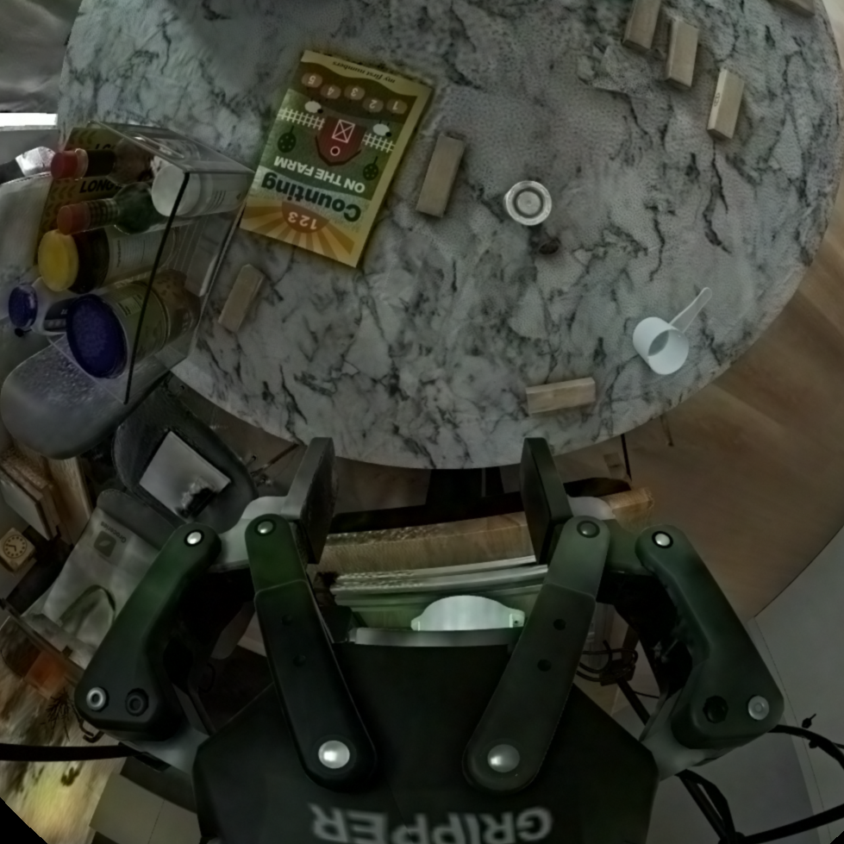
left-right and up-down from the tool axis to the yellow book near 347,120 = left 8.2 cm and up 15.2 cm
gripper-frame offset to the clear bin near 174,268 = left 23.8 cm, up 3.4 cm and forward 21.3 cm
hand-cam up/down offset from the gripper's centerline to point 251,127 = up 16.3 cm
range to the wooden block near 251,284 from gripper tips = 34.5 cm
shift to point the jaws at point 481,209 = right 4.3 cm and up 6.2 cm
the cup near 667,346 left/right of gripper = right
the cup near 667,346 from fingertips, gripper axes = right 24.9 cm, down 6.2 cm and forward 25.5 cm
